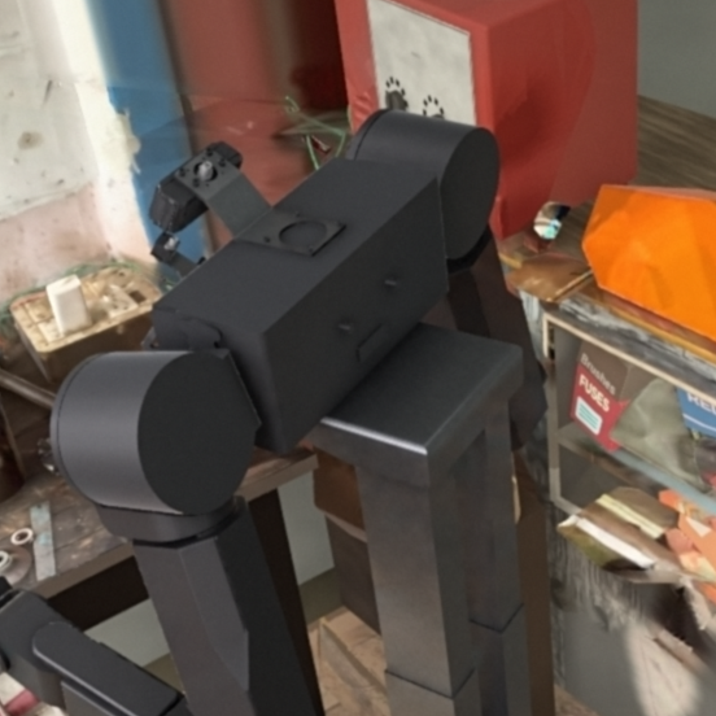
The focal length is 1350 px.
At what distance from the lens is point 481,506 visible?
1.211 metres

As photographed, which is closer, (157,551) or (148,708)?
(157,551)

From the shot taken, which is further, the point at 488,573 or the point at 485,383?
the point at 488,573

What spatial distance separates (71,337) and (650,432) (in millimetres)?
827

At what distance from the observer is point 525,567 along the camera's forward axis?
2.082 metres

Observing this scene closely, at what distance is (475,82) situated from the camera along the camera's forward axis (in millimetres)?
1727

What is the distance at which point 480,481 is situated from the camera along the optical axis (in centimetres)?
119.4

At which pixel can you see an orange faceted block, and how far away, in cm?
[675,250], 171.1 cm

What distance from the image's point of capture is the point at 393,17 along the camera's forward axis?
1829mm

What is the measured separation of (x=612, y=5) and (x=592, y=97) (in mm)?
116

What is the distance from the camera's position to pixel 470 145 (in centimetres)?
123.0

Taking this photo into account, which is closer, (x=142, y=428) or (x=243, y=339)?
(x=142, y=428)

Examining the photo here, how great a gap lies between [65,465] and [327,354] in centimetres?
22.6

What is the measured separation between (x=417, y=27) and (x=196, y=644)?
39.98 inches

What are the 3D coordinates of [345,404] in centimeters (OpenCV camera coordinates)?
(-1.0, 3.8, 111.0)

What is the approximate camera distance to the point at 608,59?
1792 millimetres

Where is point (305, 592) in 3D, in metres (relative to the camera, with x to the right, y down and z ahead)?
(-0.103, 0.464, 2.655)

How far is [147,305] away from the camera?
1986 millimetres
